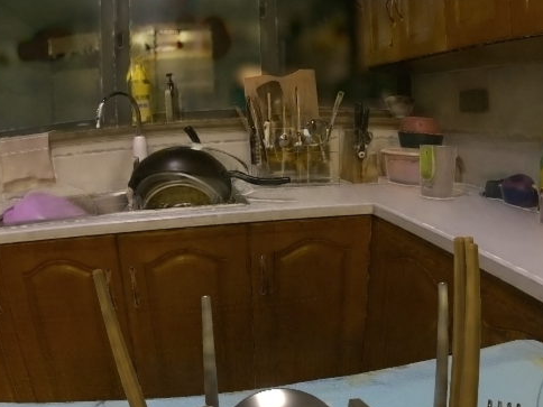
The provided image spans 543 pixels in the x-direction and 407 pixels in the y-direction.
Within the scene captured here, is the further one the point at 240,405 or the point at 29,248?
the point at 29,248

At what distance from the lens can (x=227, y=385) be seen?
3.974 feet

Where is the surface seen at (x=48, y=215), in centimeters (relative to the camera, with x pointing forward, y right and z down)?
(112.6, -65.6, 2.4)

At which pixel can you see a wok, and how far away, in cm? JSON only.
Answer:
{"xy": [162, 170], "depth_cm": 116.8}

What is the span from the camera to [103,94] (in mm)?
1656

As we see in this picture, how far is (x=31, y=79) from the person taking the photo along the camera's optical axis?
5.228ft

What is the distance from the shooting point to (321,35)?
1835 mm

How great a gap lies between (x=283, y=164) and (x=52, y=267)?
89.1cm

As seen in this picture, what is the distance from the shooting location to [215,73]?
5.805 ft

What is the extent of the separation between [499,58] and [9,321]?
5.632 ft

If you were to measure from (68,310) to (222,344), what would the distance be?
0.462 m

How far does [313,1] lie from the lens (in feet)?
5.902

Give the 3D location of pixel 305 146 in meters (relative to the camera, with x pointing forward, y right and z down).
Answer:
(1.531, 0.125, -0.210)

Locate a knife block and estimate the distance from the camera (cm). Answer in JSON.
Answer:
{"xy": [359, 145], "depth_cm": 161.4}

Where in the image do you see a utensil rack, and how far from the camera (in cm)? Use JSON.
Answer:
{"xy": [313, 165], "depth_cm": 155.2}

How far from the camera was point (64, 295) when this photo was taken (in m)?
1.057

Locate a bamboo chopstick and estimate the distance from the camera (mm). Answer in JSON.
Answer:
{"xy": [139, 401], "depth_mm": 134}

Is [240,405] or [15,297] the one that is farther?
[15,297]

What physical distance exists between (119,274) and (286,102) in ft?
2.933

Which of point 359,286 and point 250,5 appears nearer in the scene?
point 359,286

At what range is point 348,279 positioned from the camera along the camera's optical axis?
48.60 inches
